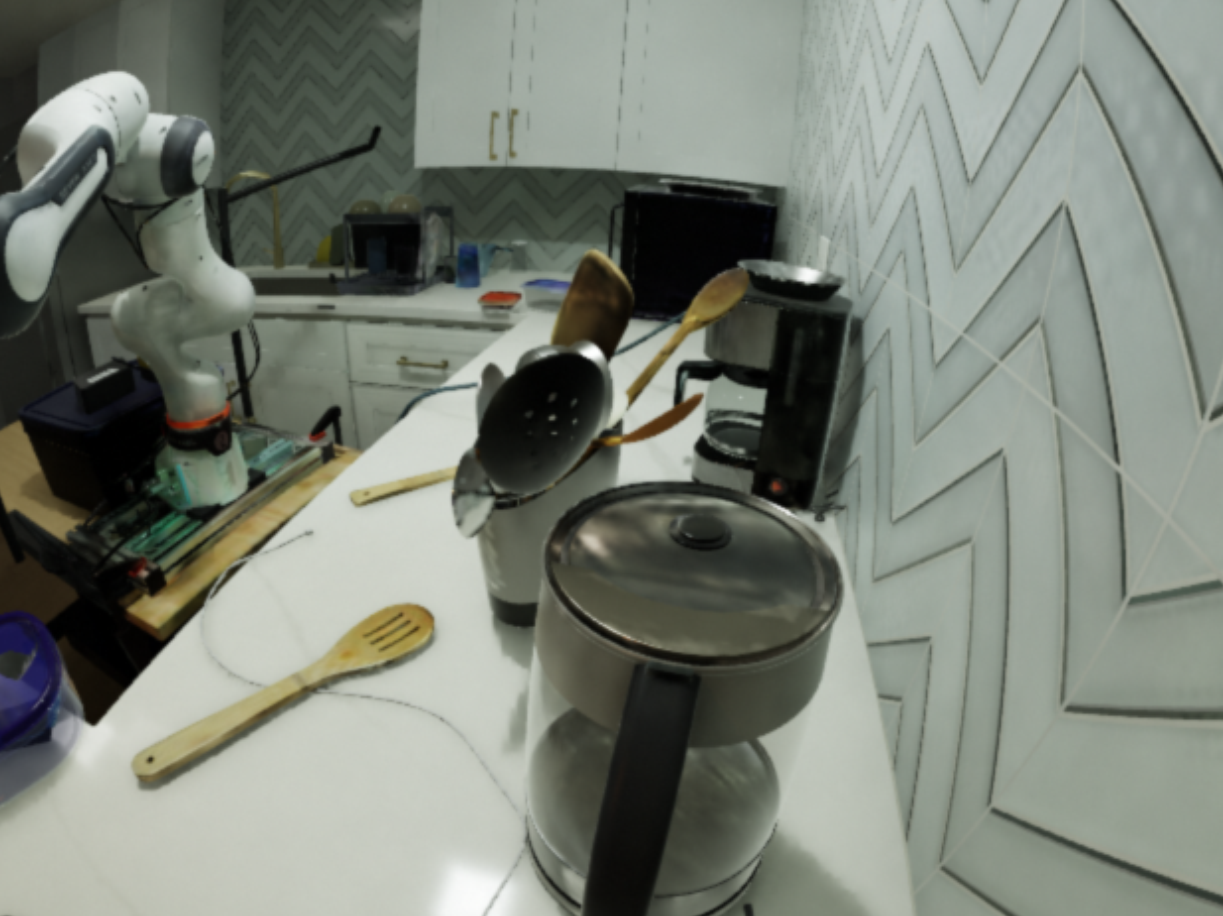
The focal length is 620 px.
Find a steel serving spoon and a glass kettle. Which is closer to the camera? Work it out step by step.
Steel serving spoon: pixel (464, 498), depth ≈ 38.1 cm
Glass kettle: pixel (674, 659), depth ≈ 20.4 cm
Comparison: 20.4 < 38.1
Closer to the camera: glass kettle
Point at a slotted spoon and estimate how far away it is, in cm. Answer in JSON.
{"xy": [516, 401], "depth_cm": 27.9}
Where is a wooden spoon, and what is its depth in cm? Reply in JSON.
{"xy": [732, 292], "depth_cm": 53.8}
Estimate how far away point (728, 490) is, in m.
0.31
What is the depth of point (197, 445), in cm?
86.4
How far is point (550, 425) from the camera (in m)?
0.30
